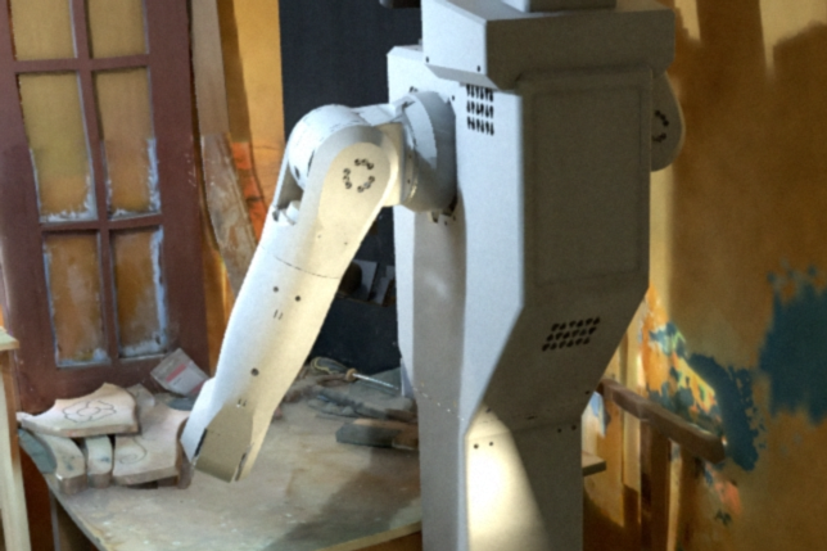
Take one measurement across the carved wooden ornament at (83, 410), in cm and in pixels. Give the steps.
Real span ≈ 15.8 cm
Edges: (42, 414), (137, 406)
Apparent span = √((137 - 42)² + (414 - 406)²) = 95 px
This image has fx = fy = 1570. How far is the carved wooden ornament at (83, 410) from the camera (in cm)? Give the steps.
Distance = focal length × real span / apparent span = 1570 × 15.8 / 95 = 261.1 cm
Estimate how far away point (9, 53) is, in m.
2.612
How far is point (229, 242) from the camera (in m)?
2.879
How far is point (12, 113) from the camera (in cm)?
263.6
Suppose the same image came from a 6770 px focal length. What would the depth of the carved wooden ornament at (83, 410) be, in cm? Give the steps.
Distance = focal length × real span / apparent span = 6770 × 15.8 / 95 = 1126.0 cm
